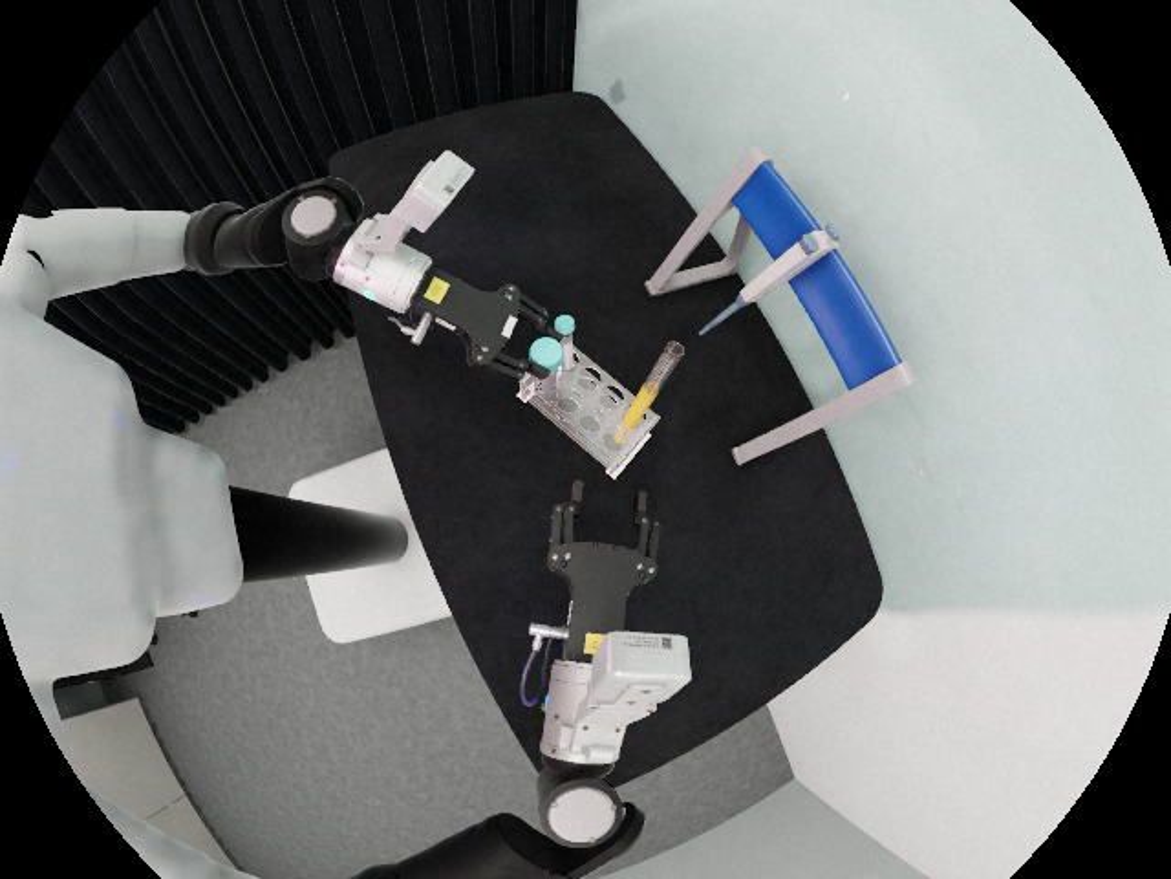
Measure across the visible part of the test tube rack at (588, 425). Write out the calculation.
Physical span ≈ 8.6 cm
Edges: (565, 431), (611, 377)
Span in pixels = √((611 − 565)² + (431 − 377)²) = 71 px
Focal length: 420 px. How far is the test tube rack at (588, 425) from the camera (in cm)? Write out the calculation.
Depth = focal length × physical span / span in pixels = 420 × 8.6 / 71 = 50.9 cm
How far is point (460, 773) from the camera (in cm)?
106.4
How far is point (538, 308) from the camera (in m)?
0.404
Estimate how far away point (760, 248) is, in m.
0.563
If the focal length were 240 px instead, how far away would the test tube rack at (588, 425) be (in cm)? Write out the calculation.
Depth = focal length × physical span / span in pixels = 240 × 8.6 / 71 = 29.1 cm
